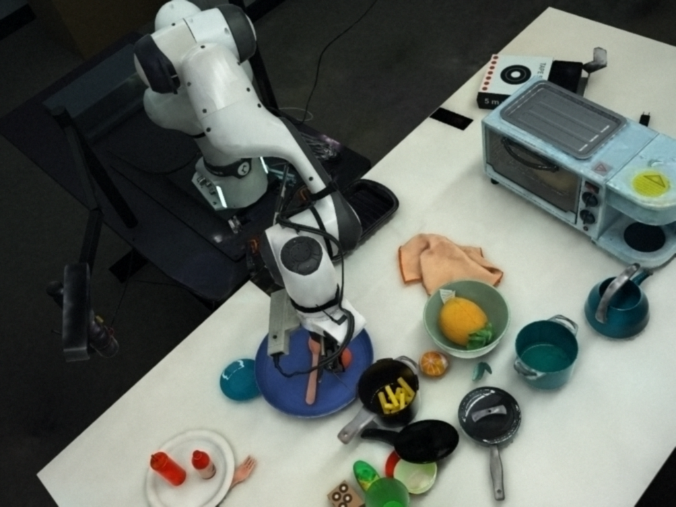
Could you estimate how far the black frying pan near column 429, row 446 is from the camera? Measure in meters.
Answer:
The camera is 1.23 m from the black frying pan near column 429, row 446.
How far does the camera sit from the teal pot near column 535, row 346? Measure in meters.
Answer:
Depth: 1.34 m.
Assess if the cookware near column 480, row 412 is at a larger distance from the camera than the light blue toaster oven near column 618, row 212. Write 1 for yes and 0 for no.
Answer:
0
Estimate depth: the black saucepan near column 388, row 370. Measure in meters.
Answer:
Roughly 1.32 m from the viewpoint.
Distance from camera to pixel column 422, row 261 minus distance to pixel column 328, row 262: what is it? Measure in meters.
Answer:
That's about 0.40 m.
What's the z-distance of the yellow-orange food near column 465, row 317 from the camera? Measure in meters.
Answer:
About 1.32 m.
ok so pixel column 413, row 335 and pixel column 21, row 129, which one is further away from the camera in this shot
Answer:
Pixel column 21, row 129.
